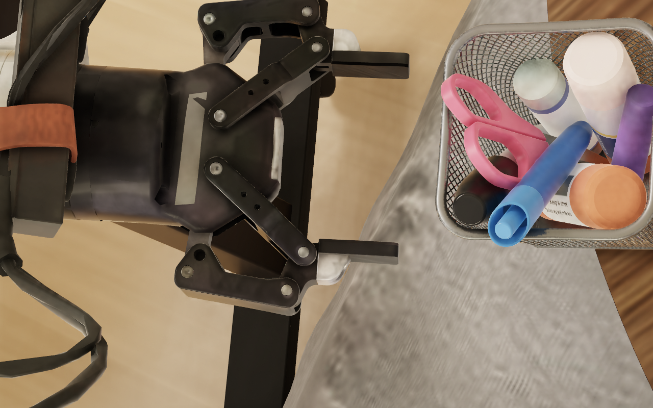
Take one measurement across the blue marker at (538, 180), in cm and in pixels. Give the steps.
True size ~ 1.6 cm
Edges: (527, 172), (555, 193)
Apparent size = sqrt((555 - 527)**2 + (193 - 172)**2) = 35 px
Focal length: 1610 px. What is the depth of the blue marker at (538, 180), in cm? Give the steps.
Depth = focal length * true size / apparent size = 1610 * 1.6 / 35 = 73.6 cm
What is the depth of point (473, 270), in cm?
132.7
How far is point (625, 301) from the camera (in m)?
0.782
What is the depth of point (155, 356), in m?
1.945
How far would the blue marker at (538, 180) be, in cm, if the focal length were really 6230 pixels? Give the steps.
Depth = focal length * true size / apparent size = 6230 * 1.6 / 35 = 284.8 cm
